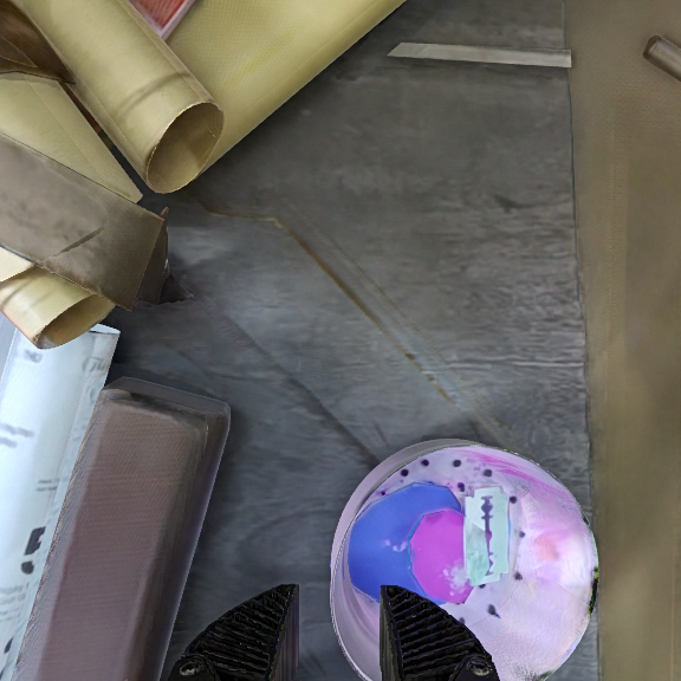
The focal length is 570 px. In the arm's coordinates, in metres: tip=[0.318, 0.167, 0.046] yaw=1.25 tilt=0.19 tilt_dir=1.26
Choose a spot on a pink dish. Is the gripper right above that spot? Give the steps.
Pink dish: at (521, 629)
Going straight down, the gripper lands at: (318, 550)
Offset right in the picture ≈ 0.084 m
Offset up in the picture ≈ -0.032 m
Picture right, in the arm's axes = (cos(yaw), sin(yaw)) = (cos(1.25), sin(1.25)) = (0.315, 0.949)
Picture up, in the arm's axes = (-sin(yaw), cos(yaw)) = (-0.949, 0.315)
Move = offset right × picture right + offset up × picture up = 0.084 × (0.315, 0.949) + (-0.032) × (-0.949, 0.315) = (0.057, 0.070) m
Goal = tip + move = (0.318, 0.167) + (0.057, 0.070) = (0.375, 0.237) m
Distance to move = √(0.057² + 0.070²) = 0.090 m
Lined up (within 0.02 m)? 0.090 ≥ 0.02, so no
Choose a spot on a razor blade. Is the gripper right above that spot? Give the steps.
Razor blade: at (485, 506)
Going straight down, the gripper lands at: (318, 550)
Offset right in the picture ≈ 0.073 m
Offset up in the picture ≈ 0.017 m
Picture right, in the arm's axes = (cos(yaw), sin(yaw)) = (cos(1.25), sin(1.25)) = (0.315, 0.949)
Picture up, in the arm's axes = (-sin(yaw), cos(yaw)) = (-0.949, 0.315)
Move = offset right × picture right + offset up × picture up = 0.073 × (0.315, 0.949) + 0.017 × (-0.949, 0.315) = (0.007, 0.075) m
Goal = tip + move = (0.318, 0.167) + (0.007, 0.075) = (0.325, 0.242) m
Distance to move = √(0.007² + 0.075²) = 0.075 m
Lined up (within 0.02 m)? 0.075 ≥ 0.02, so no
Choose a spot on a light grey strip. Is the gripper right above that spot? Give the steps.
Light grey strip: at (516, 53)
Going straight down, the gripper lands at: (318, 550)
Offset right in the picture ≈ 0.086 m
Offset up in the picture ≈ 0.215 m
Picture right, in the arm's axes = (cos(yaw), sin(yaw)) = (cos(1.25), sin(1.25)) = (0.315, 0.949)
Picture up, in the arm's axes = (-sin(yaw), cos(yaw)) = (-0.949, 0.315)
Move = offset right × picture right + offset up × picture up = 0.086 × (0.315, 0.949) + 0.215 × (-0.949, 0.315) = (-0.177, 0.149) m
Goal = tip + move = (0.318, 0.167) + (-0.177, 0.149) = (0.141, 0.316) m
Distance to move = √((-0.177)² + 0.149²) = 0.231 m
Lined up (within 0.02 m)? 0.231 ≥ 0.02, so no
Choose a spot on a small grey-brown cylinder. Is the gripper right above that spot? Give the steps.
Small grey-brown cylinder: at (657, 45)
Going straight down, the gripper lands at: (318, 550)
Offset right in the picture ≈ 0.153 m
Offset up in the picture ≈ 0.222 m
Picture right, in the arm's axes = (cos(yaw), sin(yaw)) = (cos(1.25), sin(1.25)) = (0.315, 0.949)
Picture up, in the arm's axes = (-sin(yaw), cos(yaw)) = (-0.949, 0.315)
Move = offset right × picture right + offset up × picture up = 0.153 × (0.315, 0.949) + 0.222 × (-0.949, 0.315) = (-0.162, 0.215) m
Goal = tip + move = (0.318, 0.167) + (-0.162, 0.215) = (0.156, 0.382) m
Distance to move = √((-0.162)² + 0.215²) = 0.269 m
Lined up (within 0.02 m)? 0.269 ≥ 0.02, so no
